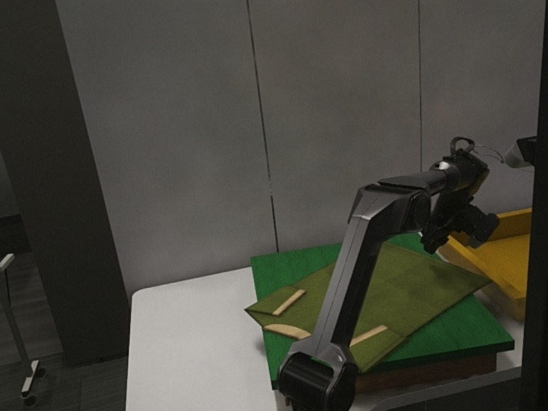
Work out how far the point at (250, 131) is from the camera's viewpoint.
about 133 cm
depth from camera for the board @ (468, 334)
about 96 cm
I'd like the distance from the camera to the point at (194, 89).
about 127 cm
From this vantage point, how far off is the point at (137, 4)?
about 118 cm
Which of these two is further from the camera: the point at (281, 140), the point at (176, 374)?
the point at (281, 140)
Camera-to-point at (273, 187) range?
about 139 cm
The board @ (468, 334) is how far from the point at (137, 4)?
about 94 cm
